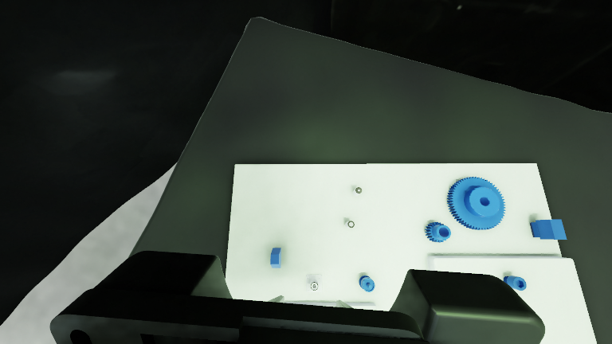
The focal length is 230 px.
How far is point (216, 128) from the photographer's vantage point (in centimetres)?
31.3

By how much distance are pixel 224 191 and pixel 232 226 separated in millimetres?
47

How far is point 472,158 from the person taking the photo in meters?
0.299

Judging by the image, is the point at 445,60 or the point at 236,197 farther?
the point at 445,60

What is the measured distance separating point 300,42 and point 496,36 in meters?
0.686

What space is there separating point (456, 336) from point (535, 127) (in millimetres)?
396

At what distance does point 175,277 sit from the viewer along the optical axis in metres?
0.044

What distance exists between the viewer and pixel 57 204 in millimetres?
793

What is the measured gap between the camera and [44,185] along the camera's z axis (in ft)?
2.319

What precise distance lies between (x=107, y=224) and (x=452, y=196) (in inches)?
51.67

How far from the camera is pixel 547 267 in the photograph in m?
0.245

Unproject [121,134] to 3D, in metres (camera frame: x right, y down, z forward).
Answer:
(-0.610, -0.123, 0.756)

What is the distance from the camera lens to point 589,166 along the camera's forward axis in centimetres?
29.4

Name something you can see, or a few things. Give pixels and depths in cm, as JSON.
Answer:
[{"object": "small blue block", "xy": [542, 229], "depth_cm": 25.3}, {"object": "blue gear wheel", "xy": [484, 207], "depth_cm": 25.6}]

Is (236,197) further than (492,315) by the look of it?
Yes

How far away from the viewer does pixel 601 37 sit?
2.064 ft

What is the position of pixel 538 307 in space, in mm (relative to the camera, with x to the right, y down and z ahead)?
(239, 140, 235)

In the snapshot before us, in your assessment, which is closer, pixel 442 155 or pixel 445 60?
pixel 442 155
